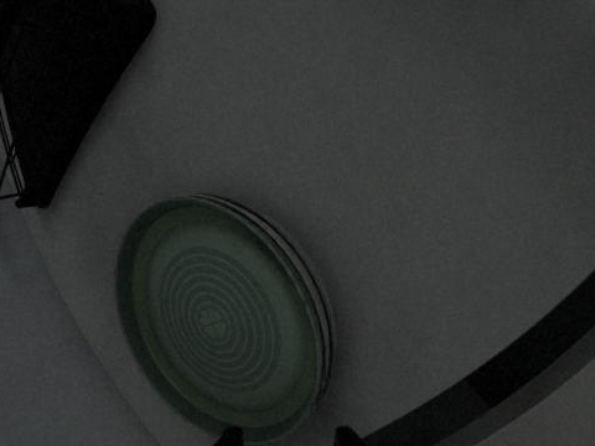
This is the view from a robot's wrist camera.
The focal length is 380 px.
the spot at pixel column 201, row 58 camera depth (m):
0.25
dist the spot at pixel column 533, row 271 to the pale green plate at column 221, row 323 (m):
0.20
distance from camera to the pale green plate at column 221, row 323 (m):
0.25
